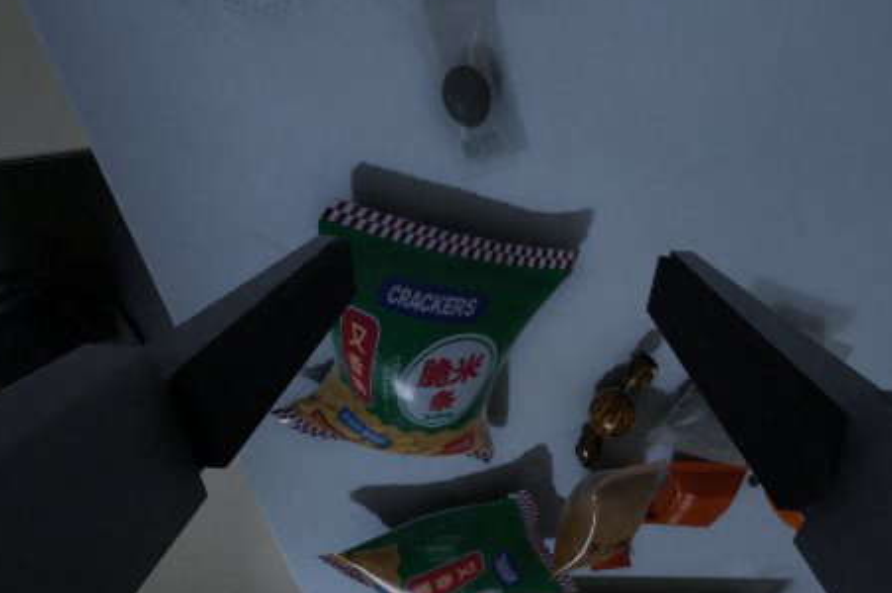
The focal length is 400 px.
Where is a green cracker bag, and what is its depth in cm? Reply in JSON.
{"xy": [412, 309], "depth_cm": 14.9}
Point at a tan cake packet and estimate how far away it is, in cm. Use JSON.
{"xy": [608, 516], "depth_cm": 19.8}
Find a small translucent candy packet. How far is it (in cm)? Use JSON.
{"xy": [477, 111], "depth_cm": 13.6}
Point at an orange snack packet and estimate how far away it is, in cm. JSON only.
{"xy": [709, 483], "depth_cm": 23.9}
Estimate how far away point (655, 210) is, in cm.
17.2
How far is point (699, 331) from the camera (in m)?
0.060
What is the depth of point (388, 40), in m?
0.138
